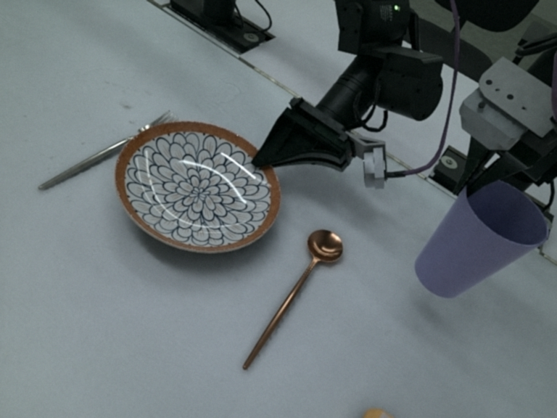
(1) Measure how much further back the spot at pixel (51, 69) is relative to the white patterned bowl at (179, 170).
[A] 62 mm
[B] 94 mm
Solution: B
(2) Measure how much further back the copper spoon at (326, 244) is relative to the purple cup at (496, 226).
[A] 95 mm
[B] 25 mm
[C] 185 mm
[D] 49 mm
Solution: A
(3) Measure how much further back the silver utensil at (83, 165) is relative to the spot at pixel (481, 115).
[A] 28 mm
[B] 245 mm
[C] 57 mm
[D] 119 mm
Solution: B
